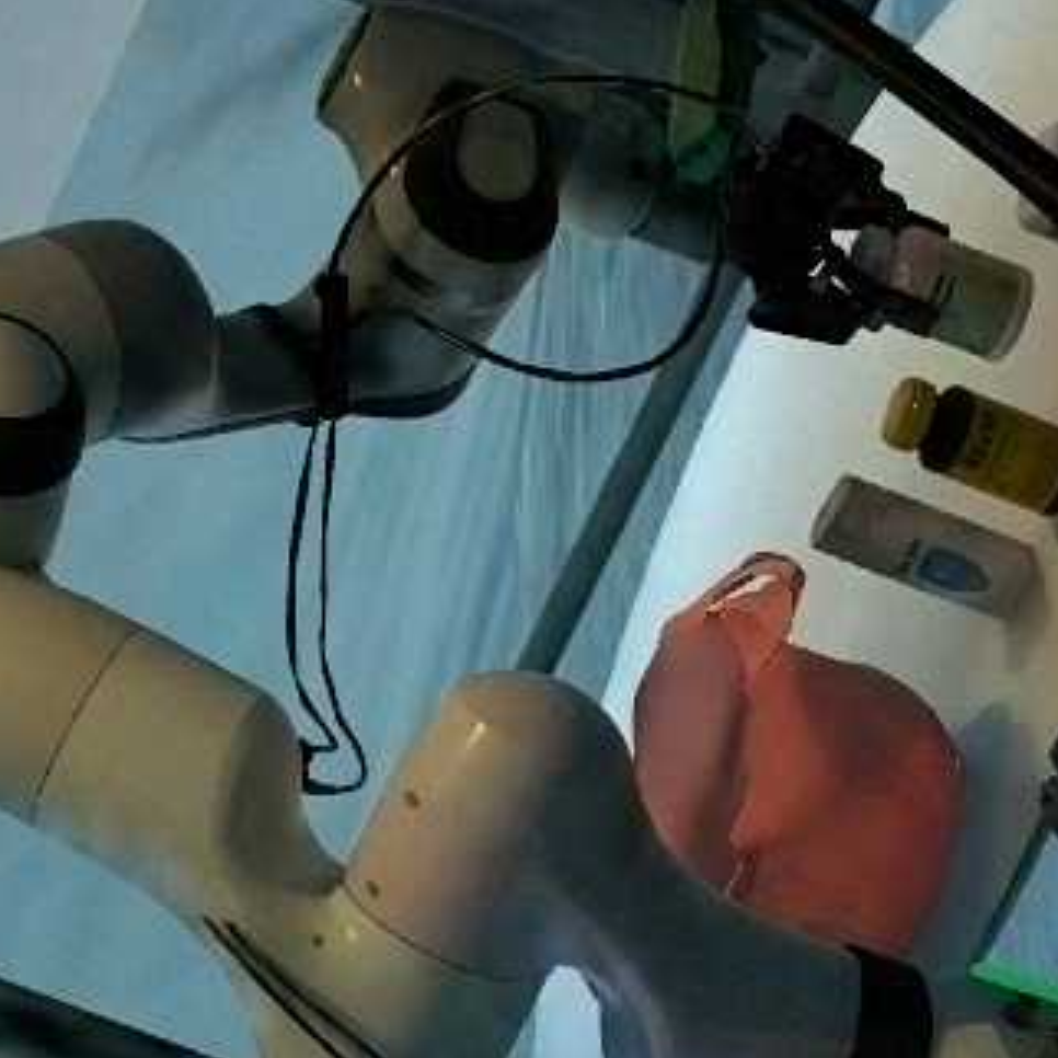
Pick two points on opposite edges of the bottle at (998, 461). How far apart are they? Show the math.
Physical span ≈ 4.8 cm
Edge pixels: (986, 492), (1019, 411)
Span in pixels = sqrt((1019 - 986)^2 + (492 - 411)^2) = 87 px
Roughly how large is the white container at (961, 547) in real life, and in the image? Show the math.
Physical span ≈ 9.2 cm
Edge pixels: (874, 528), (1024, 586)
Span in pixels = sqrt((1024 - 874)^2 + (586 - 528)^2) = 161 px
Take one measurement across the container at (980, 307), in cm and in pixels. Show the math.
Physical span ≈ 8.2 cm
Edge pixels: (884, 266), (1025, 321)
Span in pixels = sqrt((1025 - 884)^2 + (321 - 266)^2) = 151 px
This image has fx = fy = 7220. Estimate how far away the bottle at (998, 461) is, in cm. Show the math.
Distance from the camera = focal length * physical span / span in pixels = 7220 * 4.8 / 87 = 398.3 cm
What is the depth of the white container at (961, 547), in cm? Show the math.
Distance from the camera = focal length * physical span / span in pixels = 7220 * 9.2 / 161 = 412.6 cm
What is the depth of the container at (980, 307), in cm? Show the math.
Distance from the camera = focal length * physical span / span in pixels = 7220 * 8.2 / 151 = 392.1 cm
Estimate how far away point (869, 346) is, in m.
4.403
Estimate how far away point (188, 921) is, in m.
3.409
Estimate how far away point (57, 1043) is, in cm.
529.3
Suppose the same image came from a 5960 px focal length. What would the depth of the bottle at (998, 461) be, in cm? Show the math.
Distance from the camera = focal length * physical span / span in pixels = 5960 * 4.8 / 87 = 328.8 cm
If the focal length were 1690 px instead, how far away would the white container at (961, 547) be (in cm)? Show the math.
Distance from the camera = focal length * physical span / span in pixels = 1690 * 9.2 / 161 = 96.6 cm
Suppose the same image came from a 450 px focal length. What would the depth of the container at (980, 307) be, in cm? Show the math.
Distance from the camera = focal length * physical span / span in pixels = 450 * 8.2 / 151 = 24.4 cm
